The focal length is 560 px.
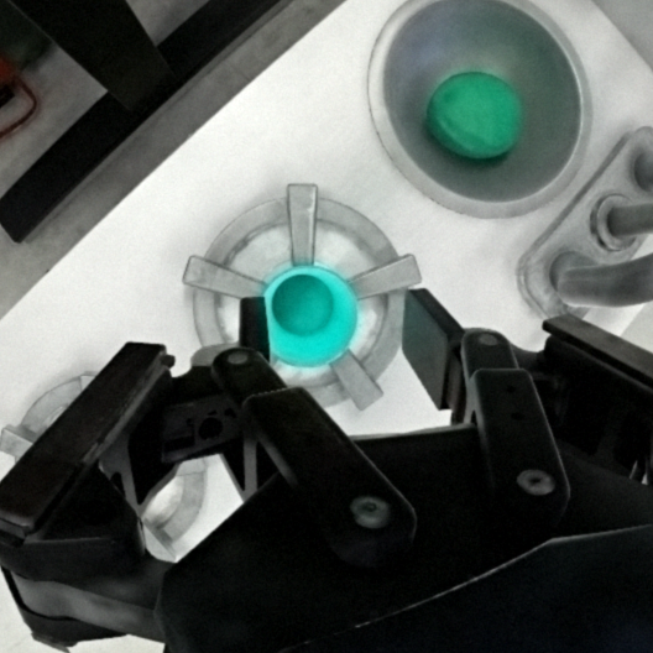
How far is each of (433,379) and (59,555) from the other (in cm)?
10.7

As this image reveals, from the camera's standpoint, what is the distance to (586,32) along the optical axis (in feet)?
1.119

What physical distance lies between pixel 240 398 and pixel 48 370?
0.936ft

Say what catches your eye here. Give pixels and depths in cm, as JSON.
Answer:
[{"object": "teal cup", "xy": [315, 335], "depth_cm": 32.7}, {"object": "green ball", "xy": [473, 114], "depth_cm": 34.6}]

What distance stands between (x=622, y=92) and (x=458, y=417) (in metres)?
0.336

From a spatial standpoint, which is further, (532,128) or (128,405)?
(532,128)

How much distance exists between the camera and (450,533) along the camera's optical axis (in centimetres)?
7.9

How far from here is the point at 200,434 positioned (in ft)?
0.397

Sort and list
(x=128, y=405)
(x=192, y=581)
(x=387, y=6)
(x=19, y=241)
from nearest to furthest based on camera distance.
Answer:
1. (x=192, y=581)
2. (x=128, y=405)
3. (x=387, y=6)
4. (x=19, y=241)

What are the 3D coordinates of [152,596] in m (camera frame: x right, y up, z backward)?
(-0.023, -0.040, -0.073)

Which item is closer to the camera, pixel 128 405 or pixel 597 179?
pixel 128 405

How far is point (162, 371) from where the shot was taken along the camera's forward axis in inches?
4.49

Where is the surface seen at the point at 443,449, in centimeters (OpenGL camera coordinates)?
(2.1, -2.2, -9.8)

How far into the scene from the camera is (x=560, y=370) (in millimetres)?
128

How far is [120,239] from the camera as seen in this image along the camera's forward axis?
0.333 meters

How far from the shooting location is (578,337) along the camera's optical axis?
123 mm

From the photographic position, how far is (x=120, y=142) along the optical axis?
0.725 m
